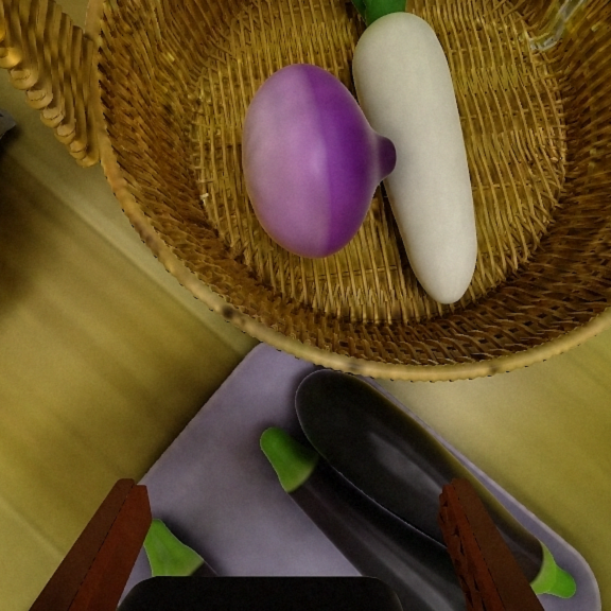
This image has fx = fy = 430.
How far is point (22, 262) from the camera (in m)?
0.24
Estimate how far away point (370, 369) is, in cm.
14.3
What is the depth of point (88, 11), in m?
0.16
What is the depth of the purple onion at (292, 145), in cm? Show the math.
Actual size: about 6.2 cm
Edge pixels: (250, 103), (364, 218)
Apparent size = sqrt((364 - 250)^2 + (218 - 103)^2) = 162 px
Depth = focal length * actual size / apparent size = 430 * 6.2 / 162 = 16.5 cm
